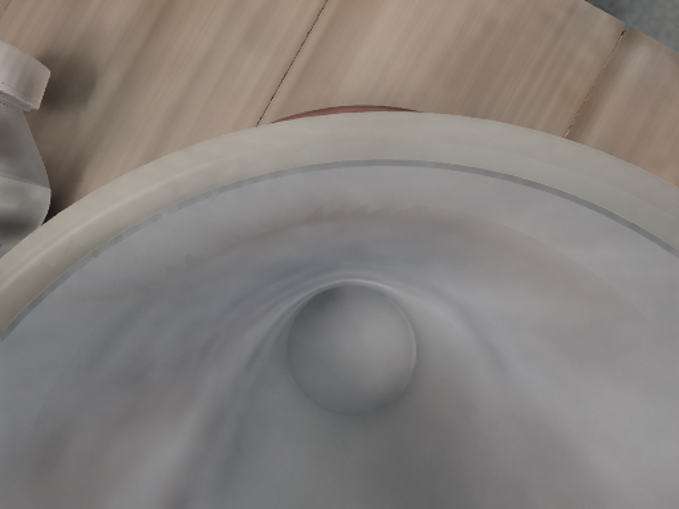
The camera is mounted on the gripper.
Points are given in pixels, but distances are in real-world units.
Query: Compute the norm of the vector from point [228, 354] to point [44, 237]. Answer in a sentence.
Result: They're about 70 mm apart.
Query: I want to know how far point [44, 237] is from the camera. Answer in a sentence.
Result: That's 31 mm.
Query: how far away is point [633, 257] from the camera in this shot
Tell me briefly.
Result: Roughly 37 mm from the viewpoint.
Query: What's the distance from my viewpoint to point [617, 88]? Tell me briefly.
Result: Depth: 186 mm.
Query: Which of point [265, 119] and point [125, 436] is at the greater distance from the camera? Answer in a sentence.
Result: I think point [265, 119].
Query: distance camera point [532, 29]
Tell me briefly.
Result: Around 188 mm.
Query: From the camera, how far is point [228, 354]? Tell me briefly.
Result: About 94 mm from the camera.
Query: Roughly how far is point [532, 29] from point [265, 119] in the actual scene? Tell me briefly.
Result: Around 154 mm, point to point.
